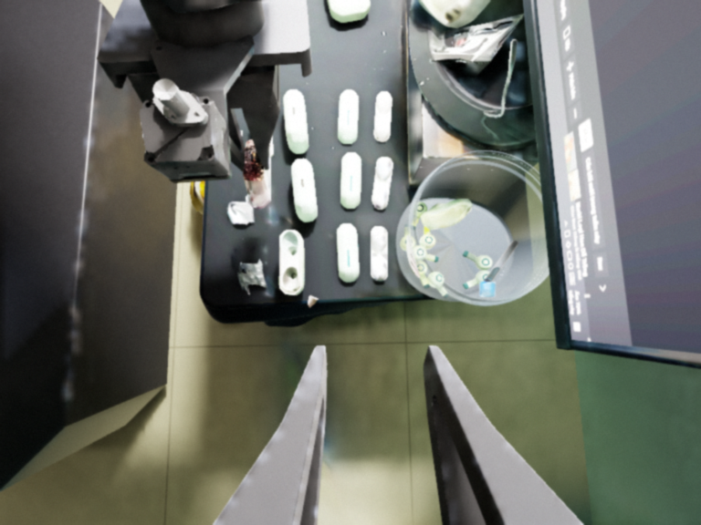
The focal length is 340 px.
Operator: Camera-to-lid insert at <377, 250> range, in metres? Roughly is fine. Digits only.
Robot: 0.35
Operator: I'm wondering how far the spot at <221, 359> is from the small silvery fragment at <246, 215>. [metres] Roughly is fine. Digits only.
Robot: 0.35
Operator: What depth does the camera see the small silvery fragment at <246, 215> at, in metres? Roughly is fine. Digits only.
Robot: 0.35
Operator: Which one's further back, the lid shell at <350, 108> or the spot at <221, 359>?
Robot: spot at <221, 359>
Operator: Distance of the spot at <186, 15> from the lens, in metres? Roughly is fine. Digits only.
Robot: 0.15
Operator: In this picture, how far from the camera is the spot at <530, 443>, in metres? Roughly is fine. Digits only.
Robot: 0.59
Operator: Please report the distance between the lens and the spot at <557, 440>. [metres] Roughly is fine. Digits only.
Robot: 0.59
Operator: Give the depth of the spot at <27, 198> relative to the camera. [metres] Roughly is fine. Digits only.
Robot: 0.38
